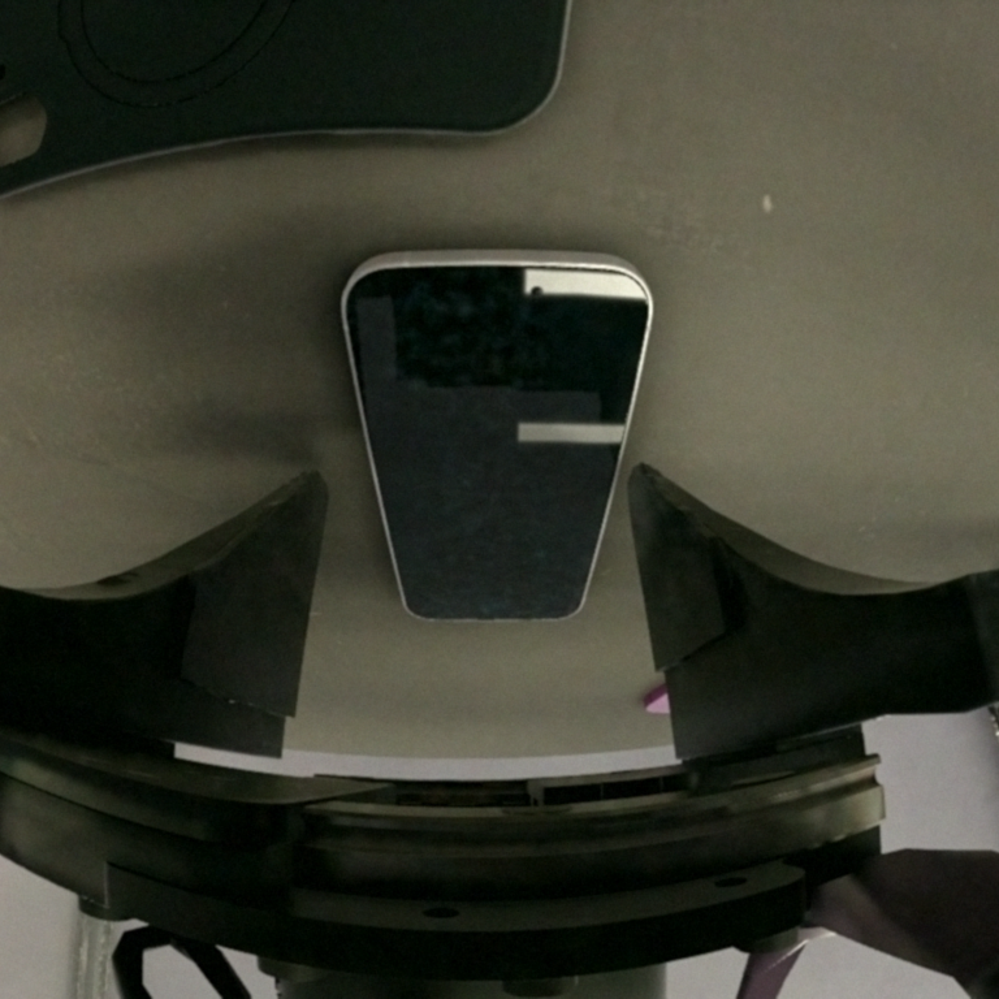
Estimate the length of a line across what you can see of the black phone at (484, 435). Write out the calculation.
Actual span ≈ 7.1 cm
Edges: (364, 435), (626, 435)
Span in pixels = 626 - 364 = 262 px
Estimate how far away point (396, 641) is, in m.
0.238
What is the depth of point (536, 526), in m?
0.163
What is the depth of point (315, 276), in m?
0.113
